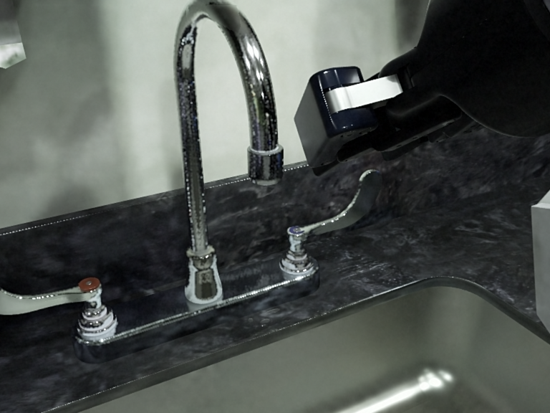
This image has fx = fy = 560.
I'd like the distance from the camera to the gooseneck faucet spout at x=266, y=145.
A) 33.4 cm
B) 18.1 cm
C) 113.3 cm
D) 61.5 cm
A)
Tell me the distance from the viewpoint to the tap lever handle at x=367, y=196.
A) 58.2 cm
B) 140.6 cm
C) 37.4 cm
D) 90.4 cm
A)
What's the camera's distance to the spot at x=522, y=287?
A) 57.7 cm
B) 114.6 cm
A)
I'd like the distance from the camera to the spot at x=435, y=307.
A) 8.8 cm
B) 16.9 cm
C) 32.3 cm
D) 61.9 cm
D)
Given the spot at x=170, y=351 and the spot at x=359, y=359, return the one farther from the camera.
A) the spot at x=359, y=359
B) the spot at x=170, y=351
A)
